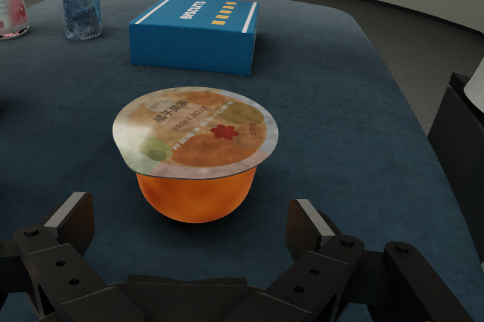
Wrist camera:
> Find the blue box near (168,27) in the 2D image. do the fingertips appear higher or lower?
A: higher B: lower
B
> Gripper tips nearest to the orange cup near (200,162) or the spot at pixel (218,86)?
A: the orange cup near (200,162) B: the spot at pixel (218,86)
A
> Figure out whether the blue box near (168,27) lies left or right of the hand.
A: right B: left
B
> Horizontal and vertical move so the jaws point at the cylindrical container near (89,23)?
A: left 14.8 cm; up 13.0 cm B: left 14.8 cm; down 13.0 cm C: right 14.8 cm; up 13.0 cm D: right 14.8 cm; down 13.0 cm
A
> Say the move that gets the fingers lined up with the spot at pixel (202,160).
Right 0.5 cm; up 2.0 cm.
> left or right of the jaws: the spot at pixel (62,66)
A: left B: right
A
